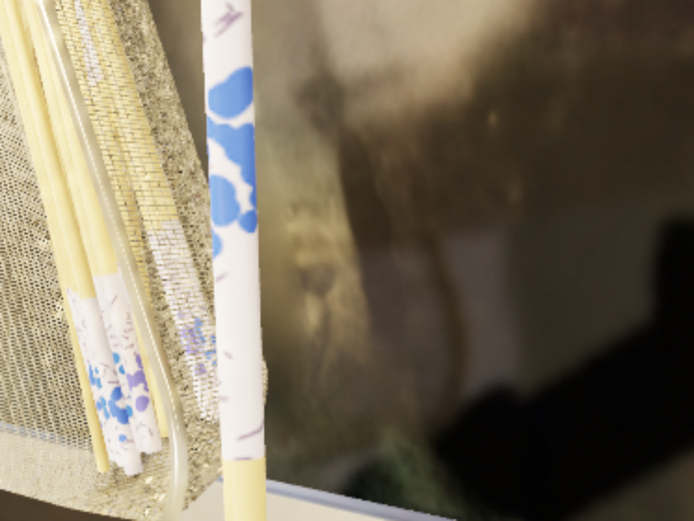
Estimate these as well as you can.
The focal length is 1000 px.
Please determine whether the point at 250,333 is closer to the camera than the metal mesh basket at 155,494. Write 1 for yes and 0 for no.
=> 1
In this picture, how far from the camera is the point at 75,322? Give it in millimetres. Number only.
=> 451
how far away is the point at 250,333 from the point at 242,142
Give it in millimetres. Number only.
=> 30
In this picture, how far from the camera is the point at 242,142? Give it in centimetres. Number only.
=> 15.0
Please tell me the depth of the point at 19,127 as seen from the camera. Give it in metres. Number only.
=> 0.496
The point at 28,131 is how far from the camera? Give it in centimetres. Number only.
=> 45.6
